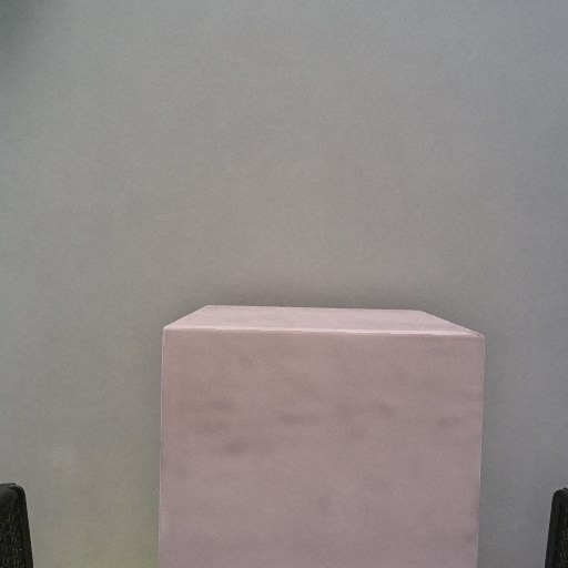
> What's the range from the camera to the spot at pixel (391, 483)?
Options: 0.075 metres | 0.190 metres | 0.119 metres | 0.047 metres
0.119 metres
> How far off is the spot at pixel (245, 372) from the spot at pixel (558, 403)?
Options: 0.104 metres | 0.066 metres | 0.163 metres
0.104 metres
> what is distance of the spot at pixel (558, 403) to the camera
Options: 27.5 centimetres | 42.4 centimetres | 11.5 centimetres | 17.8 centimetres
17.8 centimetres
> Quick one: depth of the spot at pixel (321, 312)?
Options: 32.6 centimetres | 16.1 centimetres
16.1 centimetres
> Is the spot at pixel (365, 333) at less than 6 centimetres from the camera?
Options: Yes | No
No
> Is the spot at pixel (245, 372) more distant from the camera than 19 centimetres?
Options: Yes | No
No
